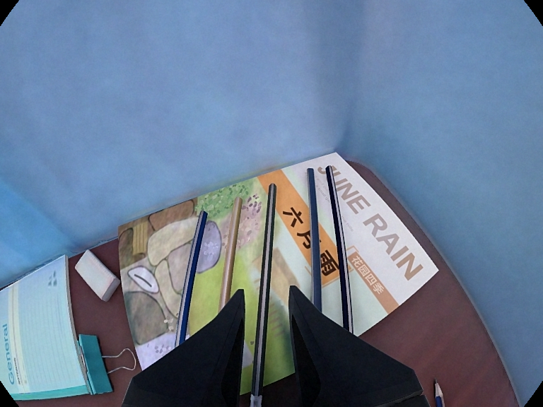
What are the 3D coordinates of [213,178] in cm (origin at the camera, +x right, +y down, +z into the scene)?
(-5.4, -2.4, 20.5)

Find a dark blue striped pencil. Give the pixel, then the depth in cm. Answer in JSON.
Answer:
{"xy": [312, 210], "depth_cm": 18.4}

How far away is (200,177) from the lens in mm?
196

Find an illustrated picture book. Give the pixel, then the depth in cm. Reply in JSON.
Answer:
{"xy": [396, 265], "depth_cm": 15.7}

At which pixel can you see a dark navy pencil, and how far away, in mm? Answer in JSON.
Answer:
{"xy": [346, 305], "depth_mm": 137}

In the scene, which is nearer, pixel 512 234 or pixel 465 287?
pixel 512 234

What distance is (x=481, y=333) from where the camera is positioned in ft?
0.403

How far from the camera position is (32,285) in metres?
0.133

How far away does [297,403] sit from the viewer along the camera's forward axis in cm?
11.1

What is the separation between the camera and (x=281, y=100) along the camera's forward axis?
17.1 cm

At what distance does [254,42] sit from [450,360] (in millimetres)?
298

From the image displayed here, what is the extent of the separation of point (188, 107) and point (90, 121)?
7.2 centimetres

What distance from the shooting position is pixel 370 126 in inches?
8.81

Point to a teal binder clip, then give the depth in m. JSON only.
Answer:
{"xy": [94, 382], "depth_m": 0.089}

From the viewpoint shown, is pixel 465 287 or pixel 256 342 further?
pixel 465 287

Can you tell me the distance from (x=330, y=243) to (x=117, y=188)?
0.183 meters

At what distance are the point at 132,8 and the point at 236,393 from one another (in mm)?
200

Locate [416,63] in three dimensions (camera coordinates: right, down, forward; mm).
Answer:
(132, -128, 146)

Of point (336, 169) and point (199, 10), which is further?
point (336, 169)

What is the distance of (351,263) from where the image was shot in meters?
0.160

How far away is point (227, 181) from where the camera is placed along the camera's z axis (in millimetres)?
216
